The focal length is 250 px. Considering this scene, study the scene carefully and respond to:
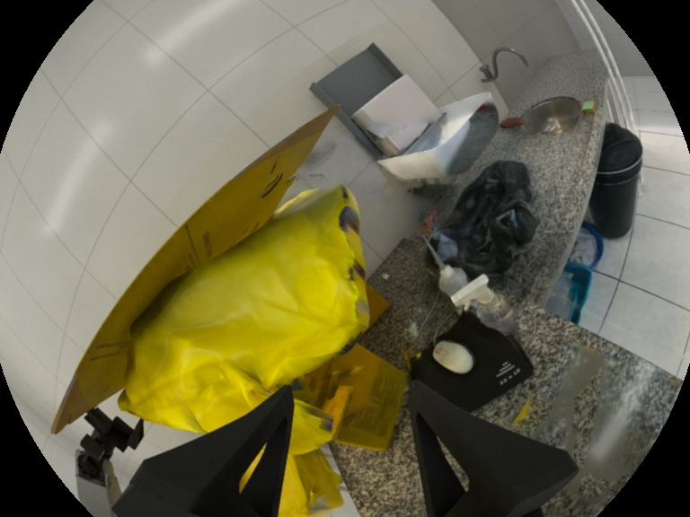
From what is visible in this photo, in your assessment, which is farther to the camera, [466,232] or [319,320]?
[466,232]

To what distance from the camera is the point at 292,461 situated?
40.1cm

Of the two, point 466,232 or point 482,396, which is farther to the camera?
point 466,232

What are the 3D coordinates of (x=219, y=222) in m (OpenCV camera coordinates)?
(-0.136, -0.039, 0.244)

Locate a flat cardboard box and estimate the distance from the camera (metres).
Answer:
(216,236), 0.269 metres

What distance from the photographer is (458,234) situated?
0.511m

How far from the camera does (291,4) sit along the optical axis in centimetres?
47.8

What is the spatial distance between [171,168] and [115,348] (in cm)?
55.4

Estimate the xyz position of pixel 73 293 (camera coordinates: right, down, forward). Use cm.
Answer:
(-90.3, 11.5, 46.0)

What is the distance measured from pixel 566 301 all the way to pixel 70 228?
1830mm

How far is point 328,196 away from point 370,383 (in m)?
0.314

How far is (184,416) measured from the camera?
13.5cm

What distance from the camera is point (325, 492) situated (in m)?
0.352

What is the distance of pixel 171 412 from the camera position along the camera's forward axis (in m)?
0.134

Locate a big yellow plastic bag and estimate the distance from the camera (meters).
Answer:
(272,307), 0.204 meters

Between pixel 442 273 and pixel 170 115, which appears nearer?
pixel 442 273

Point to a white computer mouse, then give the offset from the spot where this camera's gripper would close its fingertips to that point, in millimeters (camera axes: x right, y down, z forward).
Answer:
(454,354), offset (191, 109, 288)

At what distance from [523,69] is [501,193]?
1139 mm

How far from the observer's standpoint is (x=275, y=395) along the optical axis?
86 mm

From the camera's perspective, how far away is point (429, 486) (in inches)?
2.35
